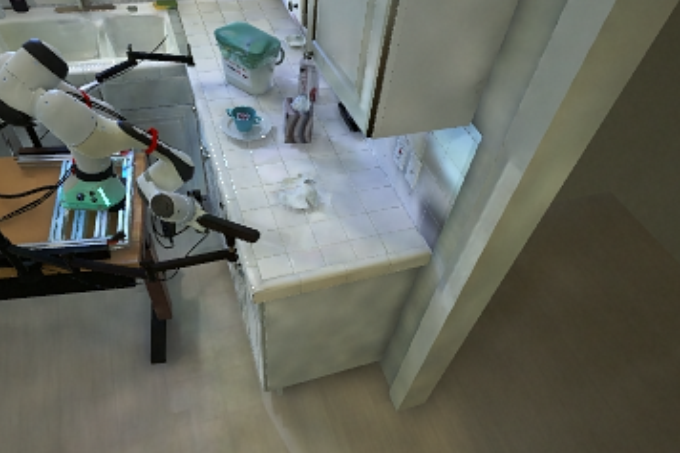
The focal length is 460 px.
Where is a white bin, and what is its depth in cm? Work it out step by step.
Position in the image: (249, 64)
Edges: (217, 42), (272, 71)
Apparent size = sqrt((272 - 217)^2 + (71 - 42)^2) = 62 px
Physical size ≈ 25.1 cm
Distance = focal length * physical size / apparent size = 460 * 25.1 / 62 = 186.2 cm
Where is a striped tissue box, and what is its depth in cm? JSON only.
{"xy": [298, 129], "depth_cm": 181.7}
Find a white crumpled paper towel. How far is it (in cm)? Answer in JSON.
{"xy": [297, 201], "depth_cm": 165.2}
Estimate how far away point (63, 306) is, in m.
2.387
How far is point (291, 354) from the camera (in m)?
1.898
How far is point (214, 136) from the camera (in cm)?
184.7
